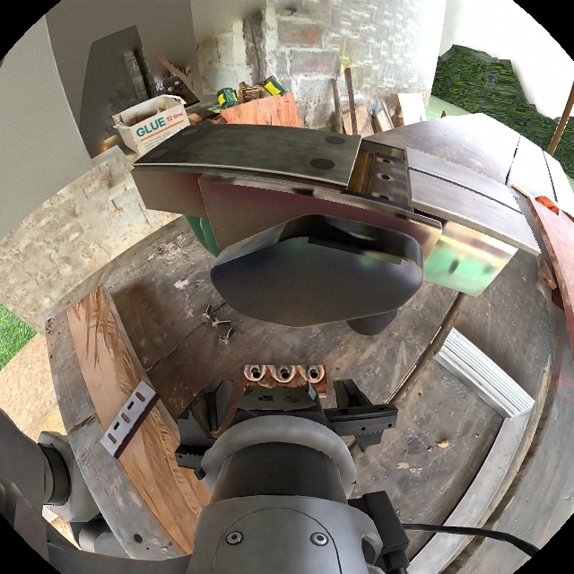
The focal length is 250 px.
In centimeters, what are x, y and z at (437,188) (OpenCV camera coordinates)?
(8.5, -5.5, 11.7)

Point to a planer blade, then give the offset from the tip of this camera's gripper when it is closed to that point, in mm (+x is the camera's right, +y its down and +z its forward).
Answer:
(139, 415), offset (-121, 30, -27)

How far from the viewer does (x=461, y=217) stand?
4.06 inches

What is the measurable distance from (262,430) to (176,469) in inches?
5.49

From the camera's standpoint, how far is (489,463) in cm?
14.5

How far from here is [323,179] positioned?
0.117m

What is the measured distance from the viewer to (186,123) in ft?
2.886

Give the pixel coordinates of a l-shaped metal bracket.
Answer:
(497,380)

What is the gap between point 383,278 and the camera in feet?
0.348

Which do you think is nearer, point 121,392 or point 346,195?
point 346,195

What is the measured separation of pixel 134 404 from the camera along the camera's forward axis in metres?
0.171

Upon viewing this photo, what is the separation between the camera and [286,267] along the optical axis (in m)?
0.124

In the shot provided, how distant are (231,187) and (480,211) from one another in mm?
138

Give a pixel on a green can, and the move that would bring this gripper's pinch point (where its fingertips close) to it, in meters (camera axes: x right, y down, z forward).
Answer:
(222, 94), offset (-0.320, -1.048, 0.787)

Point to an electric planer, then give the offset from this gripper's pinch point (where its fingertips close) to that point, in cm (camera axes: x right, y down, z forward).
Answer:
[247, 199], offset (-1.8, -12.4, -6.7)

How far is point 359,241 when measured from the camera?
0.102 metres

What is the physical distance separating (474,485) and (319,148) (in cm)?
31.5

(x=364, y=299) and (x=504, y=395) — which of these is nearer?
(x=364, y=299)

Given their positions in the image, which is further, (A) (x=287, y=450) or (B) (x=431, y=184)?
(B) (x=431, y=184)

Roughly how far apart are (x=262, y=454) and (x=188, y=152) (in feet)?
0.571

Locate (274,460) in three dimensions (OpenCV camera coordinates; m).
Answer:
(-0.004, 0.055, 0.067)
